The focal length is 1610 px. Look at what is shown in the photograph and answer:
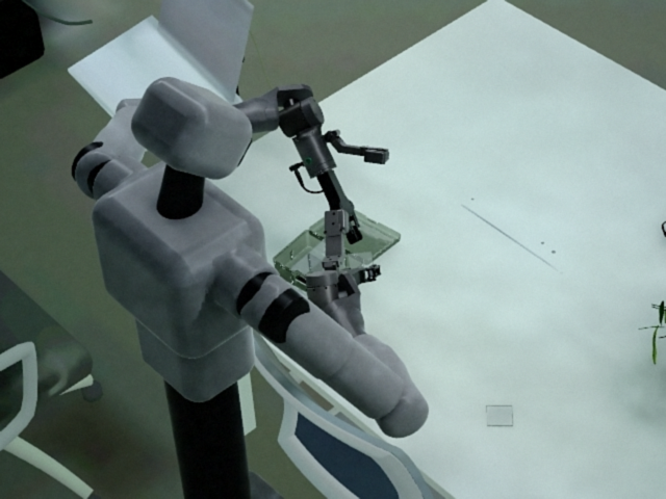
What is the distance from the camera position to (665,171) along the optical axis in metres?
3.486

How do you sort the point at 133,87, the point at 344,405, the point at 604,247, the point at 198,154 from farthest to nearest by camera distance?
the point at 133,87, the point at 604,247, the point at 344,405, the point at 198,154

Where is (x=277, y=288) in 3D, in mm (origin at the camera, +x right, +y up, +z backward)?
(-85, -60, -2457)

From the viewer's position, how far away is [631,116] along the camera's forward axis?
3620 mm

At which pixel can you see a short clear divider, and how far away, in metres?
[496, 413], 3.023 metres

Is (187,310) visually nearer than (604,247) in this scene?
Yes

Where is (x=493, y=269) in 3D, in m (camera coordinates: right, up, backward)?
(0.330, -0.042, -3.295)

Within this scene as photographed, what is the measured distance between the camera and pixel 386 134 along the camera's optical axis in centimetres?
361.4

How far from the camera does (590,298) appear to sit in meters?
3.225

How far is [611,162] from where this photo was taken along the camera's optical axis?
351.3cm

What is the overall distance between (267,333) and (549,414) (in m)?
0.780

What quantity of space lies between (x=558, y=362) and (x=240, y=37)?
3.292 feet

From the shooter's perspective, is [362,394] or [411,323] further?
[411,323]

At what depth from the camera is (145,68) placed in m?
3.664

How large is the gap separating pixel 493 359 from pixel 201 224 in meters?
0.820

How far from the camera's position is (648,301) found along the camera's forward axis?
321.2 centimetres

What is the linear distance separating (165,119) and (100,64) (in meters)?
1.277

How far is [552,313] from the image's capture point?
10.502 feet
